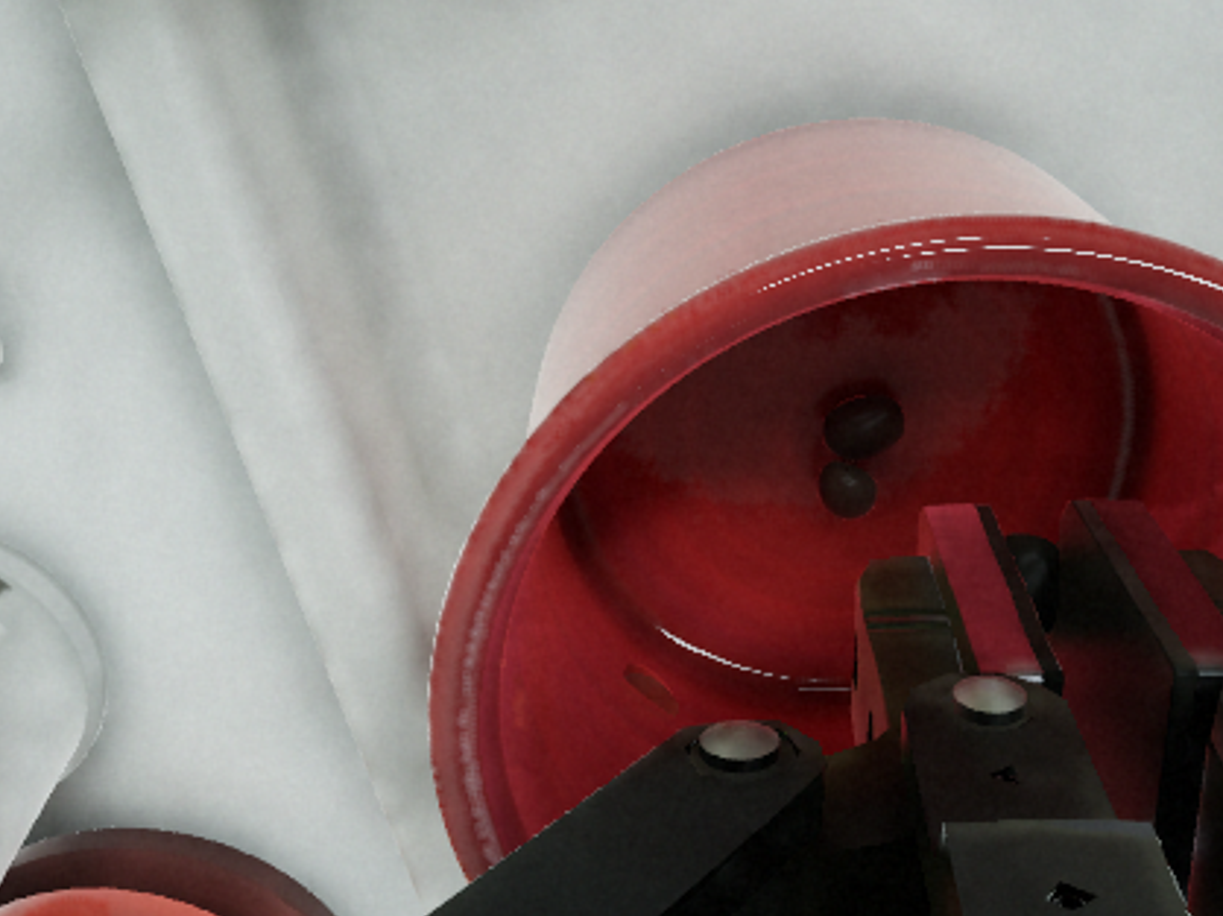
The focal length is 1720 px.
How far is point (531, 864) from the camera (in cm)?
10.7
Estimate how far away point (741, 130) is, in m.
0.205
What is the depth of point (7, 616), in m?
0.223
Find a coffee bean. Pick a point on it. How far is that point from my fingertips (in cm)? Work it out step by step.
Where the fingertips would meet: at (1019, 604), depth: about 16.7 cm
Coffee bean: at (885, 425), depth: about 21.4 cm
Forward = object depth - fingertip depth = 21.4 - 16.7 = 4.7 cm
Right of the fingertips: about -0.7 cm
Down from the fingertips: about -2.3 cm
Straight-line distance = sqrt(forward^2 + right^2 + down^2) = sqrt(4.7^2 + (-0.7)^2 + (-2.3)^2) = 5.3 cm
